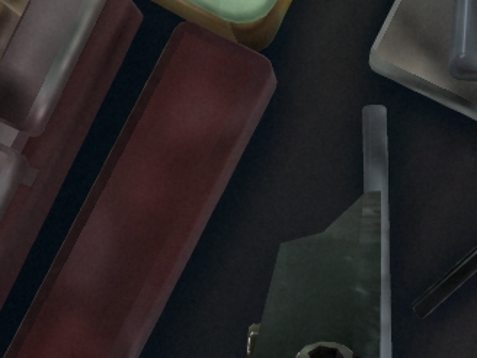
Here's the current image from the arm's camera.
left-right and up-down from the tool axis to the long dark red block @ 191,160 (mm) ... left: 58, down: 18
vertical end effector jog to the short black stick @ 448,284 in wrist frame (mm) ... down: 54
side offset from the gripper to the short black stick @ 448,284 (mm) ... right: 9
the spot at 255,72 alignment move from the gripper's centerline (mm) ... left: 43, up: 2
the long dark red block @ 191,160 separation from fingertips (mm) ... 94
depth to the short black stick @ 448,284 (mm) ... 232
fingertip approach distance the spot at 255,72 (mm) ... 83
